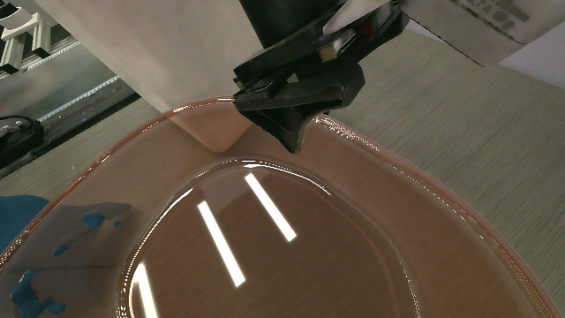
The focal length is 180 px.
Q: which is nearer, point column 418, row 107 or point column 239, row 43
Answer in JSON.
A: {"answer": "point column 239, row 43"}
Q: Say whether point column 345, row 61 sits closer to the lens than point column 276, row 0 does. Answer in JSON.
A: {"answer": false}
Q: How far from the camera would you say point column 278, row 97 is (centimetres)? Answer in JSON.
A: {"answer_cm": 11.3}
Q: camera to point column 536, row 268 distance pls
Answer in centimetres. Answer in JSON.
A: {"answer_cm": 19.0}
